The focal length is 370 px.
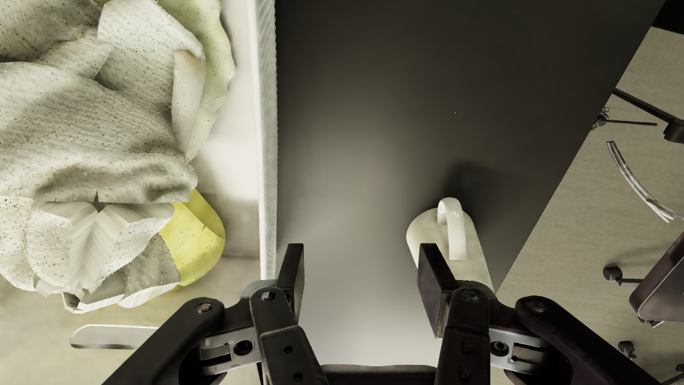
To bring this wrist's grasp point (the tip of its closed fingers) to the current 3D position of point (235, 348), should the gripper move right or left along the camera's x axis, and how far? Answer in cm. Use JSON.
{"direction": "left", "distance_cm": 4.3}

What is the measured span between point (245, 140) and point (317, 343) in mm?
350

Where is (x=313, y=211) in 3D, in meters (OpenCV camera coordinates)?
(-0.033, 0.022, 0.428)

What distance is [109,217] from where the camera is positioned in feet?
0.76

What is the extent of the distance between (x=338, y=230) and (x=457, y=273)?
5.86 inches

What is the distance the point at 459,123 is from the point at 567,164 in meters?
0.13

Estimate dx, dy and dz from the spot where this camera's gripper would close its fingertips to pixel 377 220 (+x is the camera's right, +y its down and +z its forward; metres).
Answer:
(0.033, 0.003, 0.266)

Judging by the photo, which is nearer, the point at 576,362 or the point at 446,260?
the point at 576,362

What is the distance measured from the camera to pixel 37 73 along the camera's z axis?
21.4cm

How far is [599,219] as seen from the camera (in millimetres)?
1360

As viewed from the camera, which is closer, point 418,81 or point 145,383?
point 145,383

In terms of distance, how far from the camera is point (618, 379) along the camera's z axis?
3.46 inches

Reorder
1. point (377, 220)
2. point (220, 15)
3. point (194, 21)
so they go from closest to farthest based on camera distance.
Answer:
point (194, 21) < point (220, 15) < point (377, 220)

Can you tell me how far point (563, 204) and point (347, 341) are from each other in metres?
1.10

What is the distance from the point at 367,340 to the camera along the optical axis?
1.847 feet

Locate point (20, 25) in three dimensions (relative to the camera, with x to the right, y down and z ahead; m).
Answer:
(-0.190, -0.098, 0.218)

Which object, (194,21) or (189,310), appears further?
(194,21)

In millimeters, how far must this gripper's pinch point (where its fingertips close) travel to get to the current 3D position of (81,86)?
210

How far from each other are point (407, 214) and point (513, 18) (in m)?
0.22

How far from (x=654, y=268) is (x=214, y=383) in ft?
1.65

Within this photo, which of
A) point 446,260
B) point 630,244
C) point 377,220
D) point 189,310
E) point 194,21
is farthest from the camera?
point 630,244

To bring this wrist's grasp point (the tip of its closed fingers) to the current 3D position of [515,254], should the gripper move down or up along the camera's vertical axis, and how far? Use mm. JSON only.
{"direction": "down", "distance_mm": 48}

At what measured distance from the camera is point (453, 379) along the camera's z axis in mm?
82

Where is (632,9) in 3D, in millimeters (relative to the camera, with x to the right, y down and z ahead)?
(245, -154, 312)

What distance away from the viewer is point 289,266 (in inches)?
5.61

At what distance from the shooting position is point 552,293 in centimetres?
158.1

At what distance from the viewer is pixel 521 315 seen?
0.11 meters
